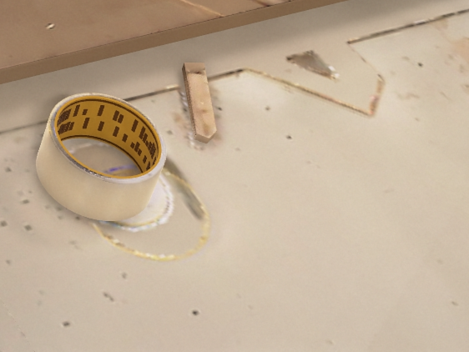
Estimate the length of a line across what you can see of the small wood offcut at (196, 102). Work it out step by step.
Actual span ≈ 1.9 cm
Opposite edges: (187, 104), (211, 100)
Apparent span = sqrt((211 - 187)^2 + (104 - 100)^2) = 24 px
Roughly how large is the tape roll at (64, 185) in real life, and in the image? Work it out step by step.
Actual span ≈ 8.8 cm
Opposite edges: (42, 137), (159, 176)
Apparent span = sqrt((159 - 42)^2 + (176 - 137)^2) = 123 px
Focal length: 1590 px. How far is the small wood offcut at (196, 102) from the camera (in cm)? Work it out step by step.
Depth = focal length * actual span / apparent span = 1590 * 1.9 / 24 = 125.9 cm
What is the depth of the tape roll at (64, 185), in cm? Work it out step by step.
Depth = focal length * actual span / apparent span = 1590 * 8.8 / 123 = 113.8 cm
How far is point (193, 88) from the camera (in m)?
1.261
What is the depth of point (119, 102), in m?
1.169
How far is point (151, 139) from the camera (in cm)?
116.3
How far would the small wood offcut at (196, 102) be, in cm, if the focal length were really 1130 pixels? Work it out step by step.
Depth = focal length * actual span / apparent span = 1130 * 1.9 / 24 = 89.5 cm
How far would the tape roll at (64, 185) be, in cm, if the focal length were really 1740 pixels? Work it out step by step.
Depth = focal length * actual span / apparent span = 1740 * 8.8 / 123 = 124.5 cm
